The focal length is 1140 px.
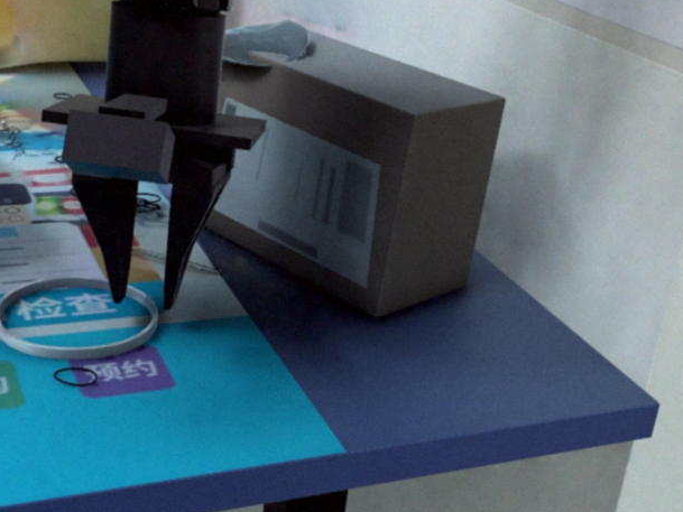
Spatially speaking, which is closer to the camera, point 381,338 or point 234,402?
point 234,402

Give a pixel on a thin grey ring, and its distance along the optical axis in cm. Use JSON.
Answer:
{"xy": [66, 280], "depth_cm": 63.9}

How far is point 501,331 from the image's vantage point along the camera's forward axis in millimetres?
651

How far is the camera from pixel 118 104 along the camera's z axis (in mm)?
501

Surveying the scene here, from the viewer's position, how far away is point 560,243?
0.690 meters

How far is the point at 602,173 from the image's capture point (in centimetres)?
64.9

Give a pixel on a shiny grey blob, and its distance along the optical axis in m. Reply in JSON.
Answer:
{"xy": [286, 40], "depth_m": 0.714}

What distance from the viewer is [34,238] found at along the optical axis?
0.698 m

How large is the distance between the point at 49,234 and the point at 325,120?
0.619 ft

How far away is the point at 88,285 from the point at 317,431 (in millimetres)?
183

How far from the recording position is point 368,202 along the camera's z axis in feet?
2.106

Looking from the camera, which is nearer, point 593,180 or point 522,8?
point 593,180

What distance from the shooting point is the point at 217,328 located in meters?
0.617

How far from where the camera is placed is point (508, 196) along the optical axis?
0.732 m

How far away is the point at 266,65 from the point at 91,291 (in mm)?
172

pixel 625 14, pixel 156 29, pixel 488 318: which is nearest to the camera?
pixel 156 29

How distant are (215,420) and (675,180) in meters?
0.271

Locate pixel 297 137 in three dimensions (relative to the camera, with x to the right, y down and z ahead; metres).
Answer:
(-0.026, -0.071, 0.676)

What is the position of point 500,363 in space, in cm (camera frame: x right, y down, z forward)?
(8.6, 5.8, 61.6)
